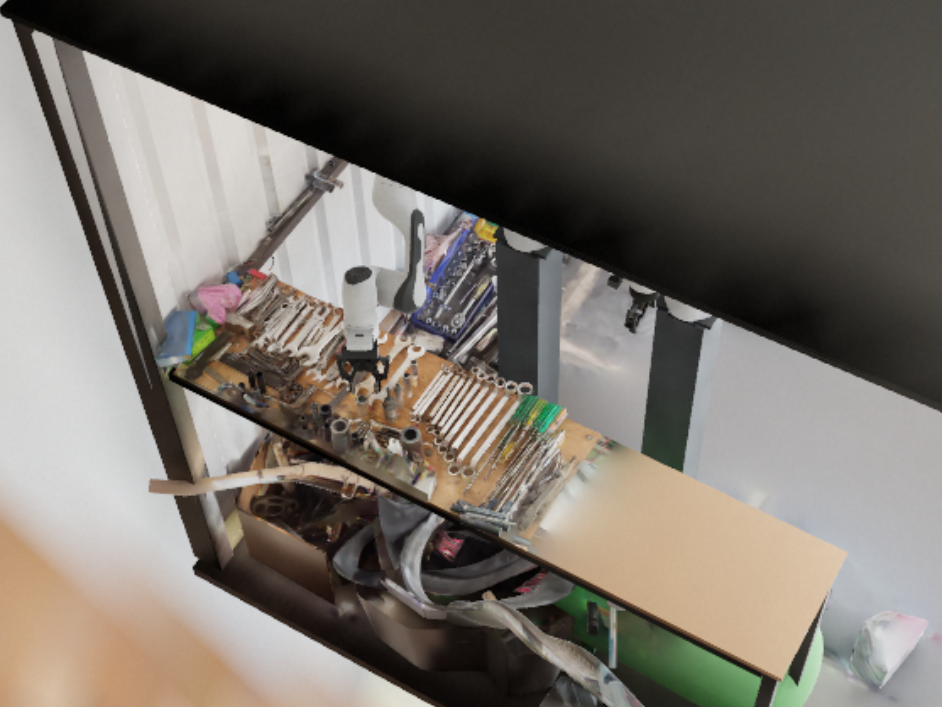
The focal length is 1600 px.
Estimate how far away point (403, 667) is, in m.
4.90
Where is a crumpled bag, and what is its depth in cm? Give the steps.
Pixel: (875, 646)
Endpoints: (857, 676), (904, 614)
Apparent size = sqrt((904 - 857)^2 + (676 - 614)^2) = 78 px
Real size: about 23.3 cm
Depth = focal length * real size / apparent size = 1600 * 23.3 / 78 = 477.9 cm
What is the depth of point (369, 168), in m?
2.95
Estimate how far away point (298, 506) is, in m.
5.05
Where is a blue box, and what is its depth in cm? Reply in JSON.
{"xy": [186, 322], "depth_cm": 425.5}
